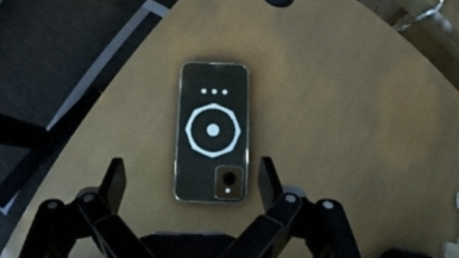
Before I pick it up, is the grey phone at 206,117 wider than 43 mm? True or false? True.
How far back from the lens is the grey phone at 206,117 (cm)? 29.4 cm.
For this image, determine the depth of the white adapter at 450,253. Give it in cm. 26.0 cm.
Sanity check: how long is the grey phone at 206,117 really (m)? 0.147 m.
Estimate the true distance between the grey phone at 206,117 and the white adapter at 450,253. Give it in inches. 15.4 in.
